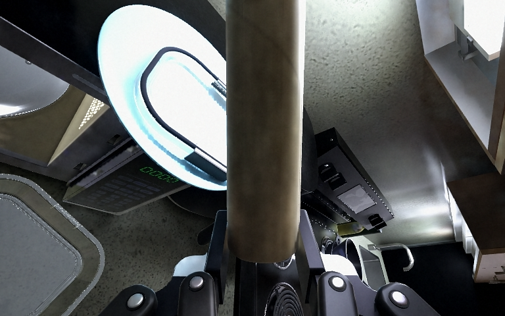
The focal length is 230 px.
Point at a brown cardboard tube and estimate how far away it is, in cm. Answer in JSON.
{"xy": [262, 154], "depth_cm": 9.0}
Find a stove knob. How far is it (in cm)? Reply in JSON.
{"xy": [326, 172], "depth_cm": 66.8}
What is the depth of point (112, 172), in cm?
26.9
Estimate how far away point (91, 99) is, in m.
0.34
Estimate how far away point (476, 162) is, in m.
0.94
